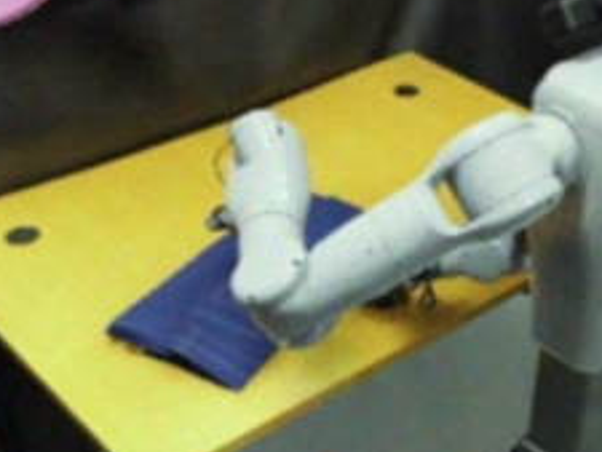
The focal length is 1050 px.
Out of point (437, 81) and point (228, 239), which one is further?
point (437, 81)

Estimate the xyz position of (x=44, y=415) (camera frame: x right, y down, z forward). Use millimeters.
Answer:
(-539, 406, 2282)

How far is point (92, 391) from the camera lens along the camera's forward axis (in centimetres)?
156.3

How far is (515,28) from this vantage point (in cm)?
269.4

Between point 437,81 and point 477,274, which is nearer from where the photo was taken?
point 477,274

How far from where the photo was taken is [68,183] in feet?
6.761

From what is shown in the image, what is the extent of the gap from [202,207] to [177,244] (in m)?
0.125

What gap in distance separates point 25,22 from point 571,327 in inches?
40.73

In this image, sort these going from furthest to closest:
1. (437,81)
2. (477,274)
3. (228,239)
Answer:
(437,81) → (228,239) → (477,274)

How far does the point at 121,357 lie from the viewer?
162.7 cm

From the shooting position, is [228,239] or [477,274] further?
[228,239]

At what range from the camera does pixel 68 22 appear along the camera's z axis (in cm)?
187.8

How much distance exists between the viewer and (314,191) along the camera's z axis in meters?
2.015

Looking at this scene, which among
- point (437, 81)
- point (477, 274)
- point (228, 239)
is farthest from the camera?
point (437, 81)

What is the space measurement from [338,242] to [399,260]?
0.075m

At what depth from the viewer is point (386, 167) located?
2.085 metres

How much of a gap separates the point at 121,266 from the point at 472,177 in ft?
2.745

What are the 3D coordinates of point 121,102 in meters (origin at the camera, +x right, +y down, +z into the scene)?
(-0.325, -0.222, 2.039)

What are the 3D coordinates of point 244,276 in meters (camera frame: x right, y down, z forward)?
(-0.064, 0.060, 1.244)

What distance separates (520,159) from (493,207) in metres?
0.060

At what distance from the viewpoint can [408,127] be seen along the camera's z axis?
2221 millimetres

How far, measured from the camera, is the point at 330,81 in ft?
7.887

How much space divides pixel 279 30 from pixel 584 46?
81.3 centimetres
